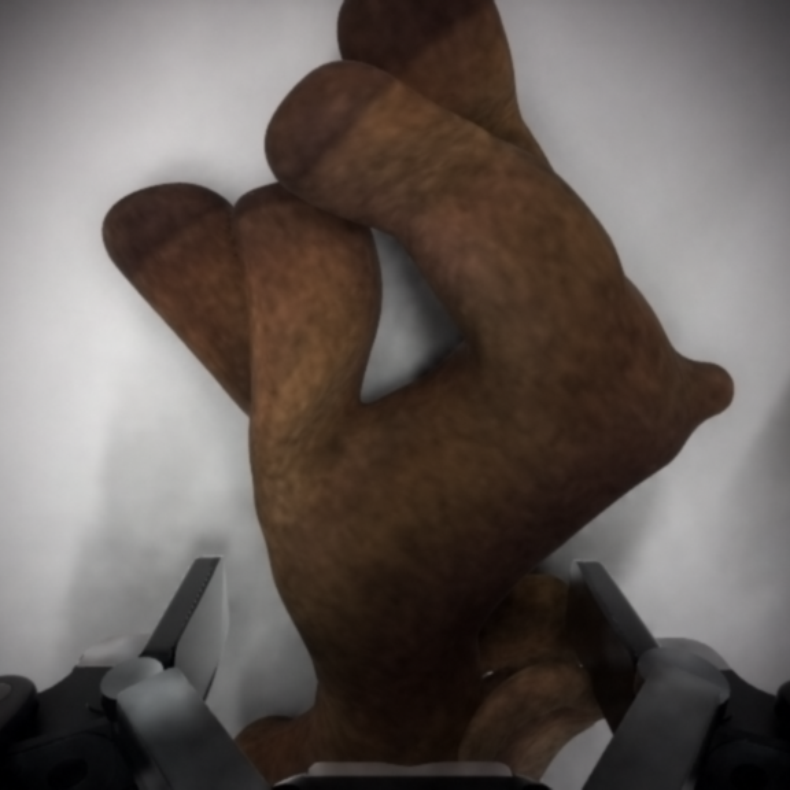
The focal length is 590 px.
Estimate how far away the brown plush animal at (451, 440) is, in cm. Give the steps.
True span ≈ 17.3 cm
Edge pixels: (338, 11), (541, 778)
Apparent span = √((541 - 338)² + (778 - 11)²) = 793 px
Distance from the camera = focal length × true span / apparent span = 590 × 17.3 / 793 = 12.9 cm
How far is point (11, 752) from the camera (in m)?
0.094
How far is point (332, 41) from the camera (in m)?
0.138
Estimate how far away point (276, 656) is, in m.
0.184
